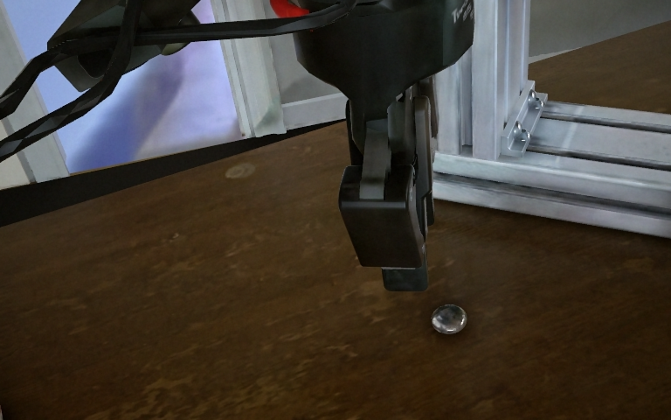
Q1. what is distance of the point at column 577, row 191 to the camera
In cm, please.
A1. 46.1 centimeters

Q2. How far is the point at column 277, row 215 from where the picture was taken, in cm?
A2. 52.5 centimeters

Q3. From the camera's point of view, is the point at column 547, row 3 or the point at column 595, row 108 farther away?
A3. The point at column 547, row 3

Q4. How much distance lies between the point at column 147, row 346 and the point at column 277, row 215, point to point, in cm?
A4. 13.2 centimeters

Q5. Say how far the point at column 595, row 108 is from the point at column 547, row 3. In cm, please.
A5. 162.7 centimeters

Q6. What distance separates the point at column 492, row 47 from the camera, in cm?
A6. 42.5 centimeters

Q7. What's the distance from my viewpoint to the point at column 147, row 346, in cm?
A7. 44.4 centimeters

